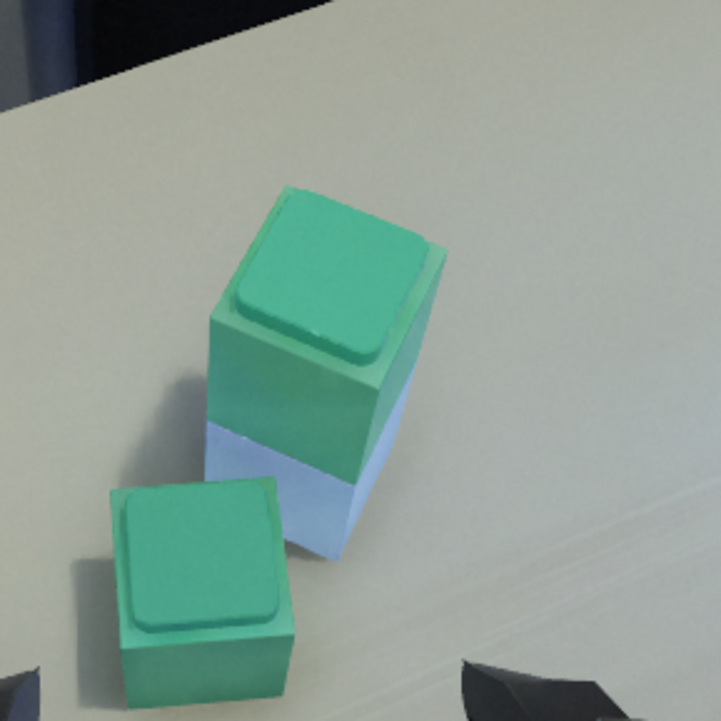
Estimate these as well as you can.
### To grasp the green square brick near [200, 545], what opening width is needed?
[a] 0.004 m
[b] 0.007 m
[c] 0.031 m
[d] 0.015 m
c

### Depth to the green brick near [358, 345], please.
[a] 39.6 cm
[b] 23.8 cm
b

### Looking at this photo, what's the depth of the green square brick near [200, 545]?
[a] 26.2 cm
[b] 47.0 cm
a

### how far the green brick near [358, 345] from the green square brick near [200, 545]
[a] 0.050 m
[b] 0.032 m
a

